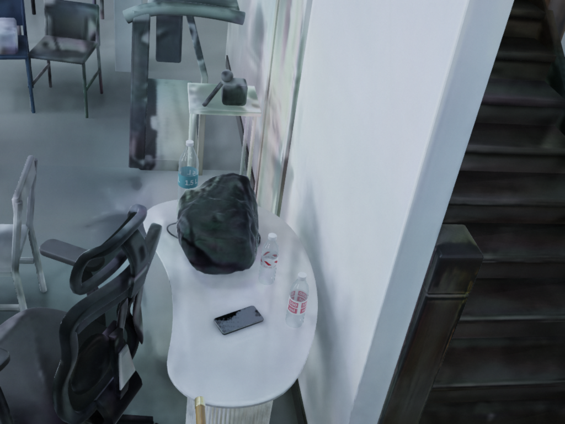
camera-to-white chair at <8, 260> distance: 9.5 ft
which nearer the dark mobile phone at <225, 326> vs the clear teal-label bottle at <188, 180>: the dark mobile phone
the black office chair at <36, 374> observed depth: 7.8 ft
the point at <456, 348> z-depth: 9.6 ft
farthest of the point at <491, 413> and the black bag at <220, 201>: the point at <491, 413>
